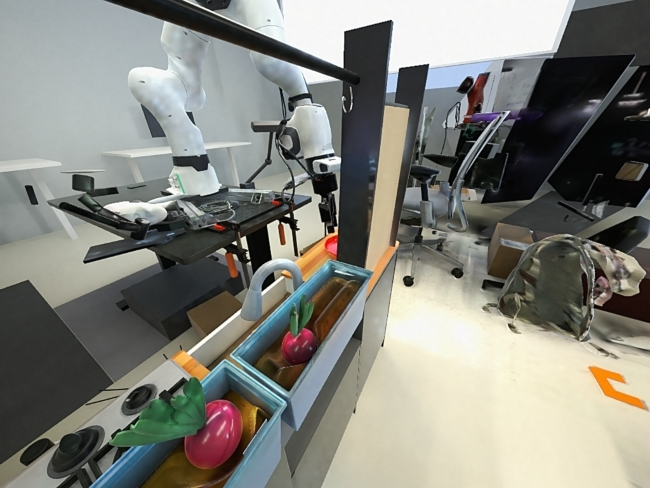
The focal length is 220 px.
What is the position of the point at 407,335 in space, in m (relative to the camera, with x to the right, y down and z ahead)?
(0.434, 0.484, 1.177)

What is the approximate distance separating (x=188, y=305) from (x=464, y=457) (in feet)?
4.398

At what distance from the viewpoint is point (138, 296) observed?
49.50 inches

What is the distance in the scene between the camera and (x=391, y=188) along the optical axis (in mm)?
688

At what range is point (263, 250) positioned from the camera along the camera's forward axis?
3.021 ft

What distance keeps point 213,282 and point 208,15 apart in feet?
4.586

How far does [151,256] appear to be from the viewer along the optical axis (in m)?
1.945

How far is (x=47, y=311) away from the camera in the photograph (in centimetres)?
136.6

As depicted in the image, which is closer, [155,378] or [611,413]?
[155,378]

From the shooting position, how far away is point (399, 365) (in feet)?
3.394

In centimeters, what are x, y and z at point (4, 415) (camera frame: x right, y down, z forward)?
(-125.2, 66.9, 87.2)

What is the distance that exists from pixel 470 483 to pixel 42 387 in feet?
5.578

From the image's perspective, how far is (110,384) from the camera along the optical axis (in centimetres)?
97.0

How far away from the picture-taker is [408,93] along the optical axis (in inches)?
24.60

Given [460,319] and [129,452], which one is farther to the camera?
[460,319]

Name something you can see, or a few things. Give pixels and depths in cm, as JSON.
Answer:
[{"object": "red radish", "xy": [204, 440], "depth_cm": 20.8}, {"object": "grey tap", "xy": [251, 302], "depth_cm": 37.9}]

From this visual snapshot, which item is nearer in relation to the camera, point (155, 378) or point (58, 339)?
point (155, 378)

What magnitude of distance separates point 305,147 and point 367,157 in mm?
243
